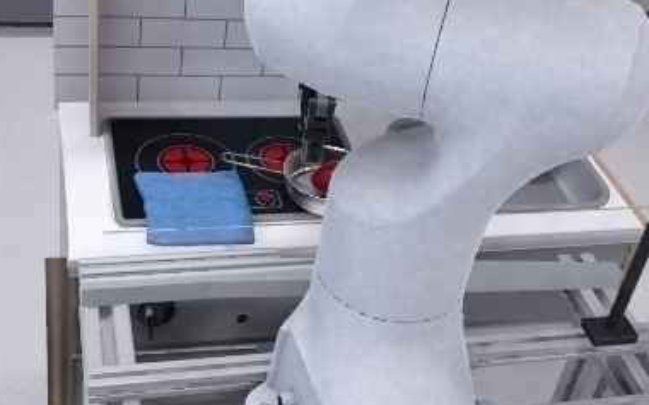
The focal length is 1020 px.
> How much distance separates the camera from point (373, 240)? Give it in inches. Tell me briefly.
Roughly 26.1 inches from the viewpoint.
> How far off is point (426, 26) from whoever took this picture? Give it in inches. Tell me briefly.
Looks like 22.6 inches.
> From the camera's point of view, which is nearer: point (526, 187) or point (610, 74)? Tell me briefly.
point (610, 74)
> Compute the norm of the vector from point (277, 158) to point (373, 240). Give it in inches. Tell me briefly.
About 19.9 inches apart.
